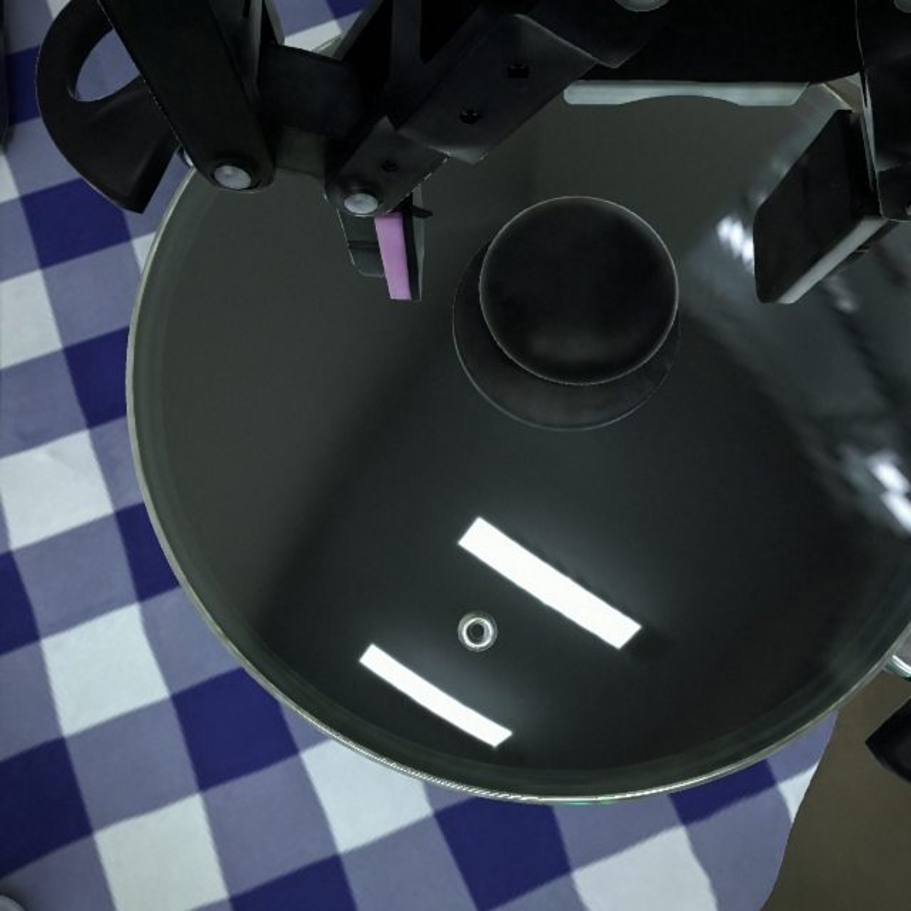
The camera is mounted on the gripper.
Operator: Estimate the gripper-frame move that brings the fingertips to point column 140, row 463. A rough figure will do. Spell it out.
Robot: left twelve centimetres, down four centimetres, forward four centimetres
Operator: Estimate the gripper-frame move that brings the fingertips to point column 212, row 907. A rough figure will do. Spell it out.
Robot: left twelve centimetres, down nineteen centimetres, forward fifteen centimetres
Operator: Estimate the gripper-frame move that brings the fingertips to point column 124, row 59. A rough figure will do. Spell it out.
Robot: left nineteen centimetres, up nineteen centimetres, forward fifteen centimetres
